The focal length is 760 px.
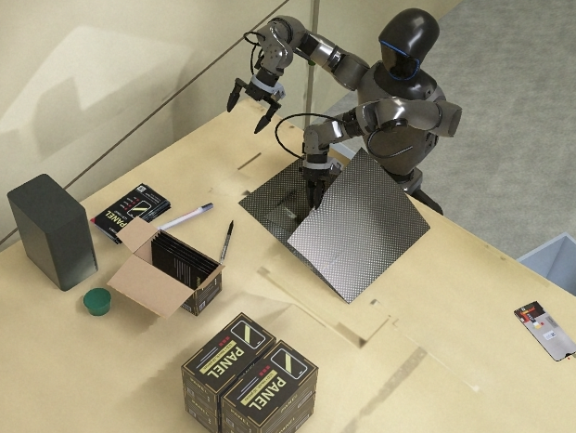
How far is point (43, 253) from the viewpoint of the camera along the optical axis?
167.6cm

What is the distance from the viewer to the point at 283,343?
4.777ft

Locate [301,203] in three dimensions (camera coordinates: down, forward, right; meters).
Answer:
(-0.034, 1.943, 0.036)

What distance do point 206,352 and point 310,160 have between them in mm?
531

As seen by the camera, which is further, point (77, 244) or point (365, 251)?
point (365, 251)

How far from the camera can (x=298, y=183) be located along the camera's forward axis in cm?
199.1

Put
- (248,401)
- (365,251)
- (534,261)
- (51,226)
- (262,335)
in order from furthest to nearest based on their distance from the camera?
(534,261), (365,251), (51,226), (262,335), (248,401)

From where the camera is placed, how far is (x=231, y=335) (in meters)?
1.465

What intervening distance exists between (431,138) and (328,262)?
440mm

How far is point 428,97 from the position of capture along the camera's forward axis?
5.877 ft

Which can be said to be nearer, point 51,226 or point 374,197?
point 51,226

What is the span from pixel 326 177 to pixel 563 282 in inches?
51.31

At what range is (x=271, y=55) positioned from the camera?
169.5 centimetres

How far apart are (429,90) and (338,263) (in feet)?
1.517

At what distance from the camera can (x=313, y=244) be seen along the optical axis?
5.737 ft

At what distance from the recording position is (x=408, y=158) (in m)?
1.930

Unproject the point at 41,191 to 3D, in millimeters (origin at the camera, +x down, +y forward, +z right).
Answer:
(-53, 1661, -535)
